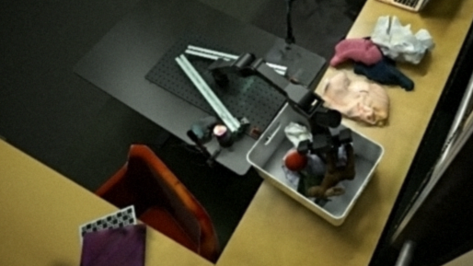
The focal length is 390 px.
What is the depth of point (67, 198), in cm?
148.5
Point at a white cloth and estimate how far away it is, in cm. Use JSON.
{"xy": [395, 43], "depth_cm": 150.9}
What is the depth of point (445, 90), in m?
2.366
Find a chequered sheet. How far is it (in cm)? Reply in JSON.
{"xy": [106, 223], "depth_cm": 142.2}
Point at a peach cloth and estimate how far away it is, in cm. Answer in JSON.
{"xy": [350, 100], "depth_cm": 150.2}
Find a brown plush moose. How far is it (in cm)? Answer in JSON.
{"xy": [328, 189], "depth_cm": 129.2}
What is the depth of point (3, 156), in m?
1.600
